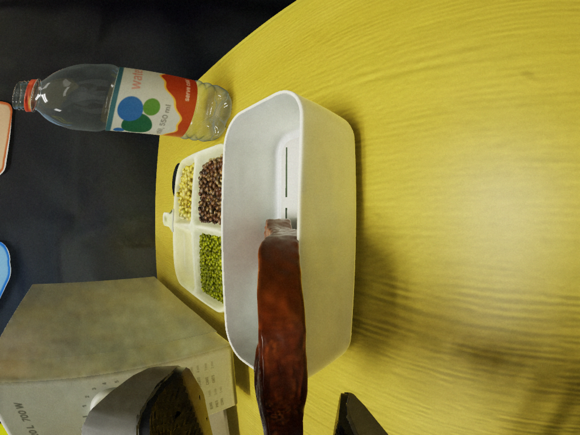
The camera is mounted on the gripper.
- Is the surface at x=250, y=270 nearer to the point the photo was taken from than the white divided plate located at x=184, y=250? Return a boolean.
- True
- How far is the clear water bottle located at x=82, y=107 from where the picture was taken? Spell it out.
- Six inches.
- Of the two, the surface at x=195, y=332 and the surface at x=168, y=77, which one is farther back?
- The surface at x=195, y=332.
